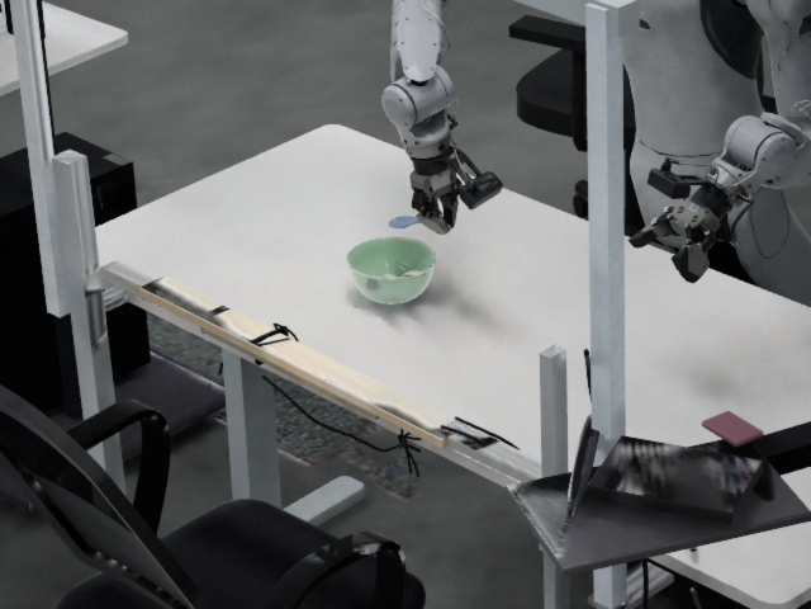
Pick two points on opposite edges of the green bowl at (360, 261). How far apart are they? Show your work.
Real span ≈ 13.9 cm
Opposite edges: (349, 270), (433, 270)
Apparent span = 433 - 349 = 84 px
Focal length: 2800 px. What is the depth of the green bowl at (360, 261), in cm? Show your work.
Depth = focal length * real span / apparent span = 2800 * 13.9 / 84 = 463.3 cm
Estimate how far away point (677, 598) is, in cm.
513.7
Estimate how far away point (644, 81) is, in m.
4.77
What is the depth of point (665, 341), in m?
4.58
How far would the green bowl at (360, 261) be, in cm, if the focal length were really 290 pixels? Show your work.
Depth = focal length * real span / apparent span = 290 * 13.9 / 84 = 48.0 cm
